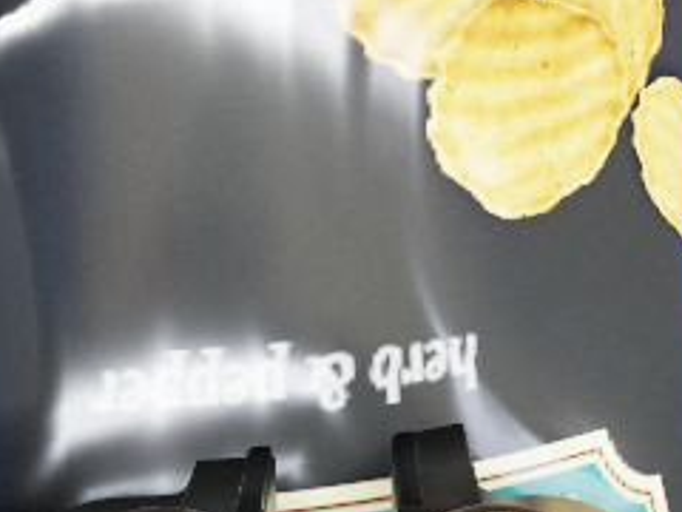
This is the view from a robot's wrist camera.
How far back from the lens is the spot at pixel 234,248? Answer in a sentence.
Relative to the camera, the spot at pixel 234,248 sits at a depth of 9.2 cm.

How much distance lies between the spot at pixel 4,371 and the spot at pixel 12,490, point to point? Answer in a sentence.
A string stretched from the spot at pixel 4,371 to the spot at pixel 12,490 would measure 1.1 cm.

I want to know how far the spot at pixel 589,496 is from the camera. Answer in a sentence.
The depth of the spot at pixel 589,496 is 10.8 cm.

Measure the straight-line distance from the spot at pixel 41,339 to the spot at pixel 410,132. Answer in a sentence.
As the crow flies, the spot at pixel 41,339 to the spot at pixel 410,132 is 3.8 cm.

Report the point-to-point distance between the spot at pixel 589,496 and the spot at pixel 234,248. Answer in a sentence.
The real-world distance between the spot at pixel 589,496 and the spot at pixel 234,248 is approximately 4.6 cm.

